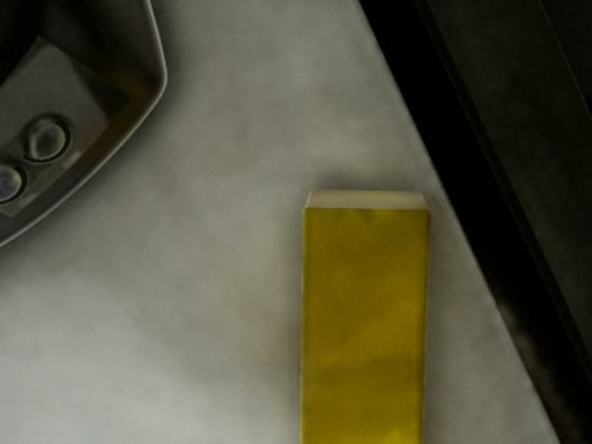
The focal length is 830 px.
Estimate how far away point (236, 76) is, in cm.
20.2
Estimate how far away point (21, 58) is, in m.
0.16
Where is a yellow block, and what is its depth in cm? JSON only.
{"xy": [378, 246], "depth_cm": 18.1}
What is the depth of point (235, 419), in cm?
21.5
